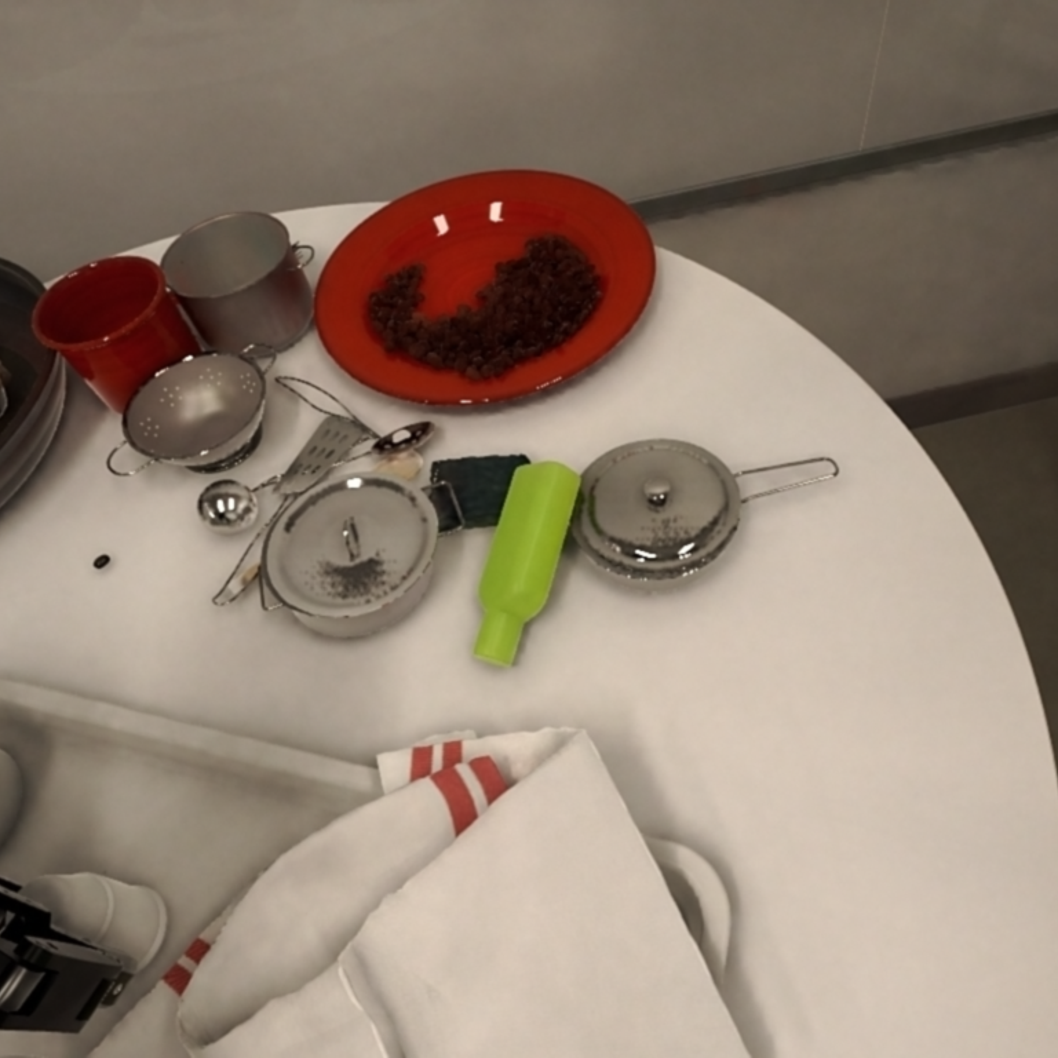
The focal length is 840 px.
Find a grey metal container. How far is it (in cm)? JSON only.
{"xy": [254, 274], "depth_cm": 67.5}
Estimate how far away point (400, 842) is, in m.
0.371
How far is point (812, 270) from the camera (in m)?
1.105
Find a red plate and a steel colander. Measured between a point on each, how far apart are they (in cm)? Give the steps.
Red plate: pixel (445, 237), depth ≈ 69.2 cm
Steel colander: pixel (163, 422), depth ≈ 58.6 cm
Offset in the image plane ≈ 24.4 cm
Depth offset = 69.2 - 58.6 = 10.6 cm
Total distance = √(offset in the image plane² + depth offset²) = √(24.4² + 10.6²) = 26.6 cm
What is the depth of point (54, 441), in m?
0.612
